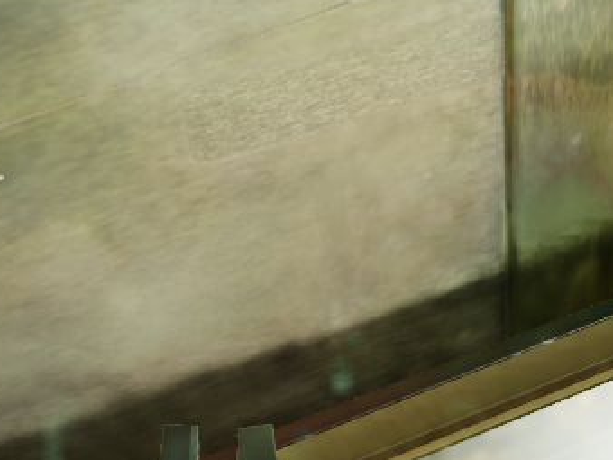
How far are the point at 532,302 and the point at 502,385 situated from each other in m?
0.143

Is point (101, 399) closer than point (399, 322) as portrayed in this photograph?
Yes

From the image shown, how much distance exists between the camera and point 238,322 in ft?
1.509

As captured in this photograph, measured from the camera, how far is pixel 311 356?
491 mm

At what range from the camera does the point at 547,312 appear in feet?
1.765

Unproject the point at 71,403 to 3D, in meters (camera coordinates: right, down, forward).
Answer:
(-0.110, 0.081, 0.443)

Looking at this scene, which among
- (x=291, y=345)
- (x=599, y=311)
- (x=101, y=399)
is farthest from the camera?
(x=291, y=345)

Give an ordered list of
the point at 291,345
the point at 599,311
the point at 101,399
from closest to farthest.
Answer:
the point at 599,311, the point at 101,399, the point at 291,345

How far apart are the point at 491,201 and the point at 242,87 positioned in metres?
0.154

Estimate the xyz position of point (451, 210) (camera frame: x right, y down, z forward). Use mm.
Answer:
(70, -10, 480)

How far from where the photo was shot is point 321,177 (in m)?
0.438

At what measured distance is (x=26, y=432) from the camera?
44.0cm

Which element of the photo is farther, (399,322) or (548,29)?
(399,322)

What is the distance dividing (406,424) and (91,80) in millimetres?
182

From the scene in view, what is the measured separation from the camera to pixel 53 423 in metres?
0.444

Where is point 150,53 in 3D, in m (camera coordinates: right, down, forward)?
(-0.061, -0.069, 0.373)

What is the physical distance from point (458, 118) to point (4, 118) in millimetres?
208

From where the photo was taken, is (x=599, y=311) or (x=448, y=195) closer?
(x=599, y=311)

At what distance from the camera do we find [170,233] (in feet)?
1.375

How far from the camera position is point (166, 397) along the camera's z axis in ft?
1.526

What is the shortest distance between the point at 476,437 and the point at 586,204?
19.2 centimetres

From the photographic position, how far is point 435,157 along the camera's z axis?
0.460 metres

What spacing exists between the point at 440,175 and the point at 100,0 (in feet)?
0.621
